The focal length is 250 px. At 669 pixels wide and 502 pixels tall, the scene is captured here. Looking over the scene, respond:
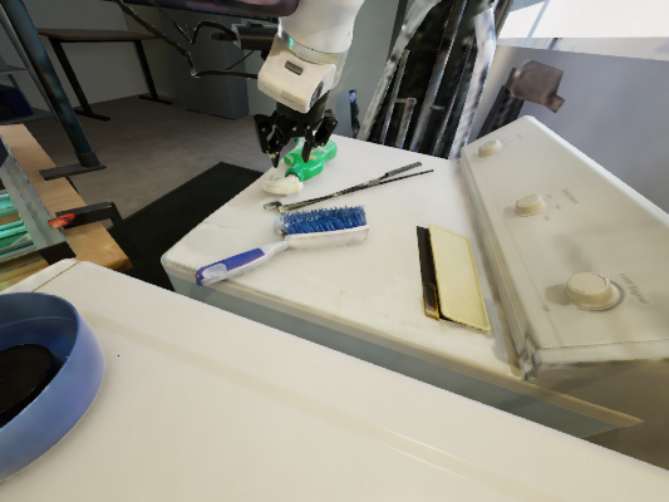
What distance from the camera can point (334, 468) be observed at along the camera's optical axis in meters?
0.16

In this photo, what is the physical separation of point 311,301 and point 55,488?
265 mm

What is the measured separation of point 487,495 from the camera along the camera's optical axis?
0.537 feet

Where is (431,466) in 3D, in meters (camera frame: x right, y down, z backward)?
(0.064, 0.145, -0.170)

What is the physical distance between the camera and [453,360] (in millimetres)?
334

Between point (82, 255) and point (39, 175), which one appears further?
point (39, 175)

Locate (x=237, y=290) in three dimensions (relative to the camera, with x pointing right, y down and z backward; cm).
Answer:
(-14.7, 6.0, -36.6)

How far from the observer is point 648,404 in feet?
0.95

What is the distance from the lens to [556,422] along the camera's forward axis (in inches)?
14.28

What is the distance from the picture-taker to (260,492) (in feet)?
0.48

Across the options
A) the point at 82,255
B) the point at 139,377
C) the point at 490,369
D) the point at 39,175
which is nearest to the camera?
the point at 139,377

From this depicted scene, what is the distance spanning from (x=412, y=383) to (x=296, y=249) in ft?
0.93

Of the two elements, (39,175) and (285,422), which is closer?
(285,422)

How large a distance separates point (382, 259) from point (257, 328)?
0.923 ft

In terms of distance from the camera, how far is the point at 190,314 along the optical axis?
0.22 m

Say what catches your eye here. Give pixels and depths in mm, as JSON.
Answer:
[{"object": "yellow tray", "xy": [452, 299], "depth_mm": 389}, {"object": "long thin black rod", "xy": [298, 205], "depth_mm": 525}]

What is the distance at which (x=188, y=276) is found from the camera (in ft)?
1.24

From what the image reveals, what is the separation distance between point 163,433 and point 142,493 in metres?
0.03
